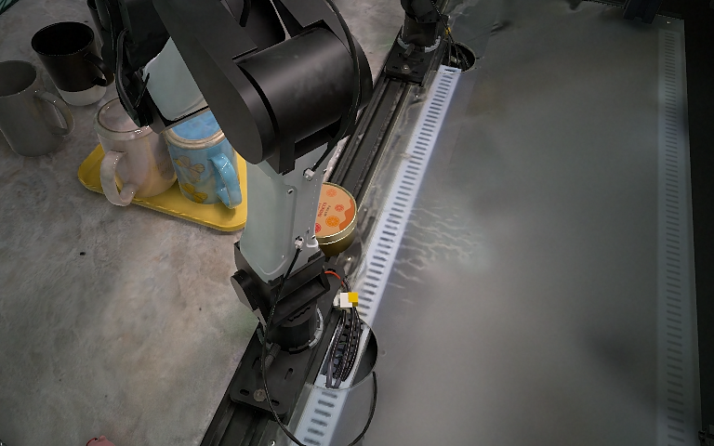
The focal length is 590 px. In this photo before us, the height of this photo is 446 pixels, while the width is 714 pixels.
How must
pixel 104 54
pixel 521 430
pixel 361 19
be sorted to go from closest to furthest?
pixel 104 54 < pixel 521 430 < pixel 361 19

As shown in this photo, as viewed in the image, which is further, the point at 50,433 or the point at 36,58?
the point at 36,58

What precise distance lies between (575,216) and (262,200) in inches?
20.84

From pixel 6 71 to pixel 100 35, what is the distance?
191 millimetres

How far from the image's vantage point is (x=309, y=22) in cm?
38.1

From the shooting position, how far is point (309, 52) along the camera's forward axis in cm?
37.2

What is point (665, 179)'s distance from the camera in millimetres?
894

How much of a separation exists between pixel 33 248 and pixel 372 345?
45.8 centimetres

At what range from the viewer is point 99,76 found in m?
0.932

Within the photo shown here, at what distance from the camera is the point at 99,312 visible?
0.718 meters

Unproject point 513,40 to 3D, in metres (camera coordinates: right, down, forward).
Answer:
(0.292, -0.340, 1.104)

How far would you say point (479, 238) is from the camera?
809mm

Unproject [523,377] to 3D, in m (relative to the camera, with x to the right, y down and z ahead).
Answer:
(0.193, 0.179, 0.685)

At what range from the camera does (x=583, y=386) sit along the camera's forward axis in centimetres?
68.1

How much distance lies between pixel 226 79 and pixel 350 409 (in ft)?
1.391

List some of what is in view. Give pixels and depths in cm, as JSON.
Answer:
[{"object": "round tin", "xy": [341, 244], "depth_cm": 77.0}, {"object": "grey mug", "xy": [21, 131], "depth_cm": 82.9}]

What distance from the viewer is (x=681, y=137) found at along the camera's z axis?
3.132 feet

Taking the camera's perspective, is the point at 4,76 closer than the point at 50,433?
No
